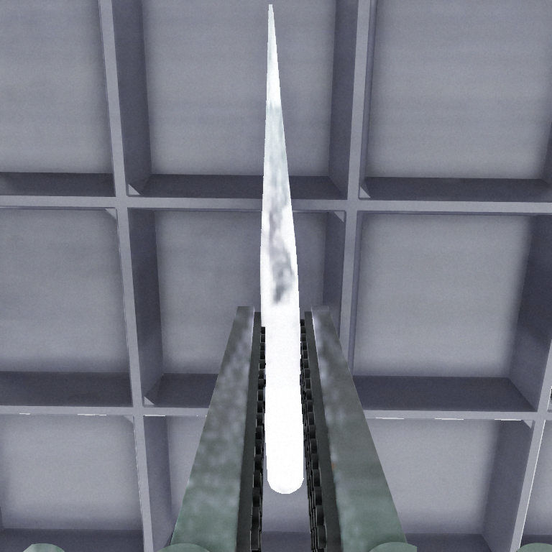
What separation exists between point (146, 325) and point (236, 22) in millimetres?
91

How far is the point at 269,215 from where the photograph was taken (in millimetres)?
130

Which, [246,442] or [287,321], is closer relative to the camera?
[246,442]

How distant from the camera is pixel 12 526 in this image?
8.08 inches

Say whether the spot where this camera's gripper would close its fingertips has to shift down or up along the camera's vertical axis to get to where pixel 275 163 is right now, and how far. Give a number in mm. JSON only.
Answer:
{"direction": "up", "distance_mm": 45}

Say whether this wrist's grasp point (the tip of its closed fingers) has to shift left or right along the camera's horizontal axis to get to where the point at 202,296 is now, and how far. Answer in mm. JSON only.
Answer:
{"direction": "left", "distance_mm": 25}

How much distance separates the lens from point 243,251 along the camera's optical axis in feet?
0.558

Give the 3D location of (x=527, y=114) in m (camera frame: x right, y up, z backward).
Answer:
(0.072, 0.046, -0.156)

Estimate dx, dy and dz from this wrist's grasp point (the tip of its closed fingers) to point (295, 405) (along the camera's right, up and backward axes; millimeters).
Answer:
(3, -16, -3)

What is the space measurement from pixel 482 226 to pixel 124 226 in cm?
10.6

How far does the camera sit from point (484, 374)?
18.4 centimetres

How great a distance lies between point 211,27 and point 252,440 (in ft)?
0.362

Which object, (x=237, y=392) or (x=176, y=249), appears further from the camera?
(x=176, y=249)

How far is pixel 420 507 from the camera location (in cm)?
20.2

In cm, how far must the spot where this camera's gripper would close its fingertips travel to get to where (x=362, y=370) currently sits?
4.7

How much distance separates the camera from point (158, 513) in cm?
19.1

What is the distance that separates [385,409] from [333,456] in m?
0.084

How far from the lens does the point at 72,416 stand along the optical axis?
0.189 m

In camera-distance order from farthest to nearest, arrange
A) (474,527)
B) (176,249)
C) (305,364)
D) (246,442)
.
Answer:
(474,527) → (176,249) → (305,364) → (246,442)

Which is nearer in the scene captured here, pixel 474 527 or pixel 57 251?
pixel 57 251

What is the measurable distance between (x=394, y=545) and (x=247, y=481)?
1.05 inches

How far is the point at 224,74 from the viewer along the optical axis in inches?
6.03

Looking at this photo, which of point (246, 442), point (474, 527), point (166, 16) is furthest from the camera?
point (474, 527)

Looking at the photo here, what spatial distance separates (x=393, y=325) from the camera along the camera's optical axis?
0.178 meters

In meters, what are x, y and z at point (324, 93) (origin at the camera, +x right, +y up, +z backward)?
(0.014, 0.051, -0.155)

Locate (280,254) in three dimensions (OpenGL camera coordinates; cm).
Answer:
(0.1, 0.5, -13.3)

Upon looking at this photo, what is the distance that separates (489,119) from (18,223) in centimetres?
14.2
